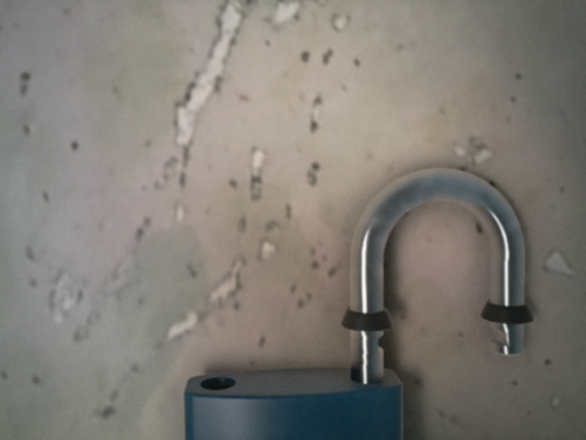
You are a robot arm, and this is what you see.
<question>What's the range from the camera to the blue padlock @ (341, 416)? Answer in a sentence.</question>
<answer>It's 4.5 inches away.</answer>
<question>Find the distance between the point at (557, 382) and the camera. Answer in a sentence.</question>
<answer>That's 5.1 inches.</answer>
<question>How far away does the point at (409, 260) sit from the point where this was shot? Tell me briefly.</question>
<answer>Roughly 5.0 inches.</answer>
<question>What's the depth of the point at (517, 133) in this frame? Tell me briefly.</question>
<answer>5.0 inches from the camera.</answer>
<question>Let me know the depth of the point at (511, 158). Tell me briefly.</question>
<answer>Somewhere near 5.0 inches.</answer>
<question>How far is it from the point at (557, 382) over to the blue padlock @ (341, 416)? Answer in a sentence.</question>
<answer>It comes to 2.1 inches.</answer>
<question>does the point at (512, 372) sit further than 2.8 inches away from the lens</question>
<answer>Yes.</answer>
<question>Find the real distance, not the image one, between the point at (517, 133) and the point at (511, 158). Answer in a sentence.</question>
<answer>I'd say 0.2 inches.</answer>
